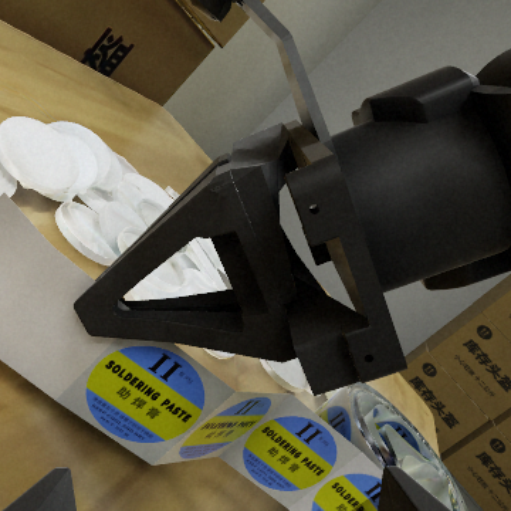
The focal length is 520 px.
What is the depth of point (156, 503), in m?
0.224
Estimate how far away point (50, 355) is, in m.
0.200
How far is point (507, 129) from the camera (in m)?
0.138
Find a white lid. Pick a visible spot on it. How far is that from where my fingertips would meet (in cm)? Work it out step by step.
Where the fingertips would meet: at (226, 491), depth ~ 10.3 cm
White lid: at (34, 141), depth ~ 32.3 cm
Ahead = object depth - fingertip depth = 32.3 - 10.3 = 22.0 cm
Right of the fingertips ~ -12.0 cm
Down from the fingertips ~ -11.9 cm
Distance = sqrt(ahead**2 + right**2 + down**2) = sqrt(22.0**2 + (-12.0)**2 + (-11.9)**2) = 27.7 cm
